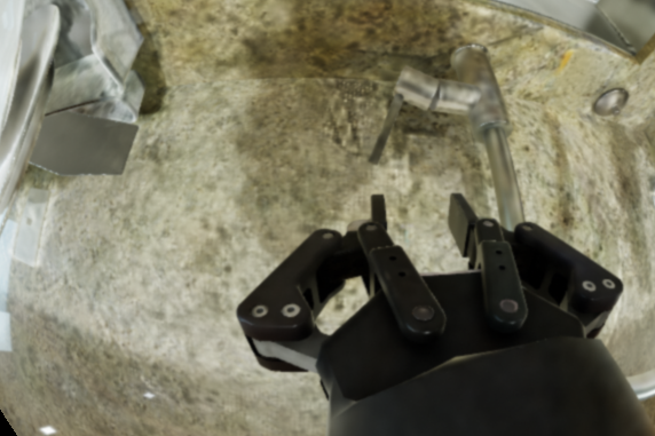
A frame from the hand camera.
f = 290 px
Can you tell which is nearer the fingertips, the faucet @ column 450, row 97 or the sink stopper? faucet
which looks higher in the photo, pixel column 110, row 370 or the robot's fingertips the robot's fingertips
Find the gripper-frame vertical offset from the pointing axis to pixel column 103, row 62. up: 4.6 inches
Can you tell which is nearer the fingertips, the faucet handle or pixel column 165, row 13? faucet handle
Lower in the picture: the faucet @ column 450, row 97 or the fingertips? the fingertips
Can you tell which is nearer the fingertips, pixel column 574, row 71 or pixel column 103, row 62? pixel column 103, row 62
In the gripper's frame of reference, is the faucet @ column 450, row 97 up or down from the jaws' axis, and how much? up: 2.3 inches
